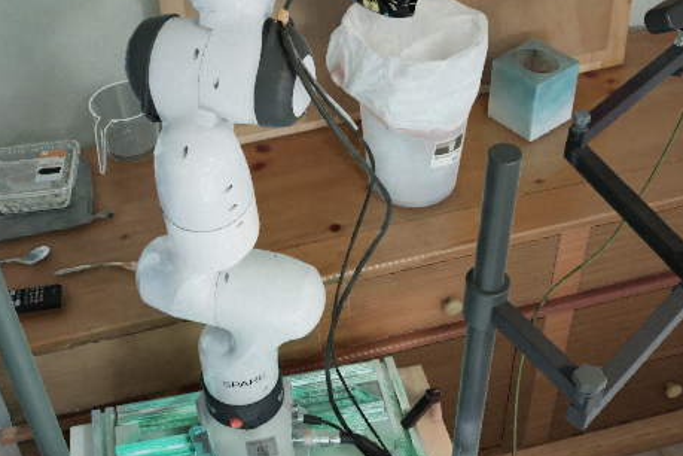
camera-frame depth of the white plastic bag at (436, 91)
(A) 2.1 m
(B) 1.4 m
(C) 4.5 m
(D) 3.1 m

(B) 1.4 m

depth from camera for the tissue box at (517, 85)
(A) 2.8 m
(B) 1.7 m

(B) 1.7 m

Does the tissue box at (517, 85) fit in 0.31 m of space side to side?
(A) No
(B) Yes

(B) Yes

